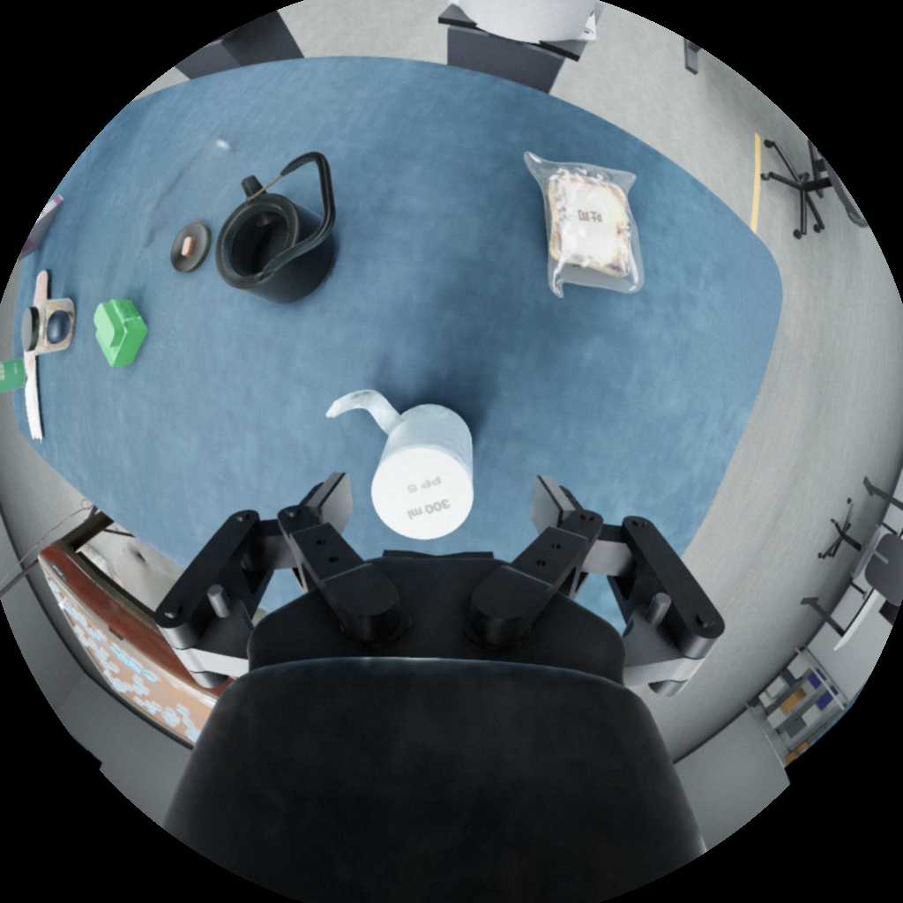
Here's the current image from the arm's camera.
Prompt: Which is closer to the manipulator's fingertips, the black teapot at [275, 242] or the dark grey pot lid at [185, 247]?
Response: the black teapot

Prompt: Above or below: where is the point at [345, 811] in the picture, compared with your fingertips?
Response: below

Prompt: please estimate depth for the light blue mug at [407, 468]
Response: 19.1 cm

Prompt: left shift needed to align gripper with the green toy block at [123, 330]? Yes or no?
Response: yes

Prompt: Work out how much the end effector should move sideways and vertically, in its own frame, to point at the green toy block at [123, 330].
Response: left by 35.2 cm and up by 12.5 cm

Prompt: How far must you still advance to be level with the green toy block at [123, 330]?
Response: 10.3 cm

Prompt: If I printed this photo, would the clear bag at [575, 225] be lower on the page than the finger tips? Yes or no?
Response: no

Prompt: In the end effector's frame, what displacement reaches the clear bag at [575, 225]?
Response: right by 11.0 cm, up by 17.7 cm and forward by 12.0 cm

